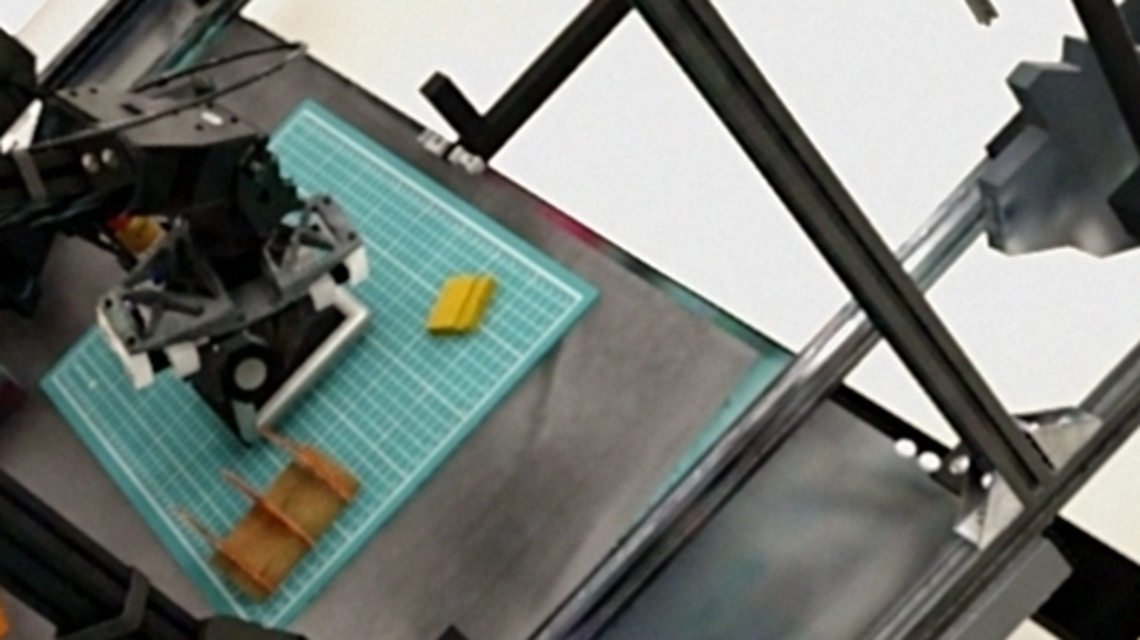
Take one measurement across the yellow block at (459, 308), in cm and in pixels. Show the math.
Actual span ≈ 4.2 cm
Endpoints: (446, 335), (476, 276)
Span in pixels = √((476 − 446)² + (335 − 276)²) = 66 px
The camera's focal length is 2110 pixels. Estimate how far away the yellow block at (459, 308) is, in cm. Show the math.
Depth = focal length × actual span ÷ span in pixels = 2110 × 4.2 ÷ 66 = 134.3 cm
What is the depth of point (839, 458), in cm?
106.5
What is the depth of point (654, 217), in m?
2.523
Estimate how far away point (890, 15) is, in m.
2.464
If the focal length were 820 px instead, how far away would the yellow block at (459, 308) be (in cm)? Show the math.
Depth = focal length × actual span ÷ span in pixels = 820 × 4.2 ÷ 66 = 52.2 cm
